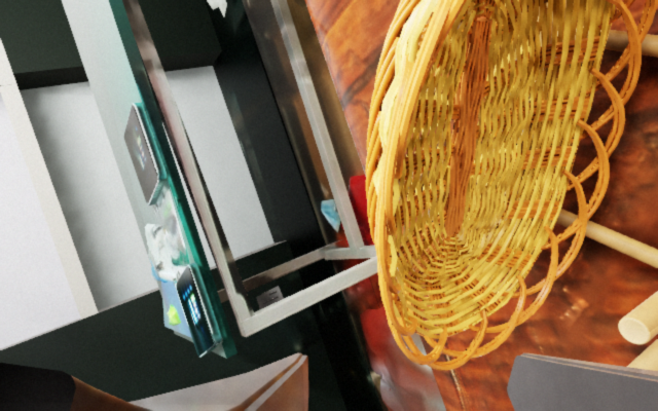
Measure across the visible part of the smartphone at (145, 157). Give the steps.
Actual size ≈ 21.0 cm
Edge pixels: (129, 110), (159, 196)
Size in the image = √((159 − 129)² + (196 − 110)²) = 91 px
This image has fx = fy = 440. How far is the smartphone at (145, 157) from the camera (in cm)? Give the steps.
Depth = focal length × actual size ÷ size in the image = 440 × 21.0 ÷ 91 = 101.5 cm
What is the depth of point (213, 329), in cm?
98.5
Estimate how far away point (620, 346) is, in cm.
25.6
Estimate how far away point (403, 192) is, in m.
0.194
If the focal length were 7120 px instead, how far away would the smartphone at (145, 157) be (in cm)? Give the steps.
Depth = focal length × actual size ÷ size in the image = 7120 × 21.0 ÷ 91 = 1643.1 cm
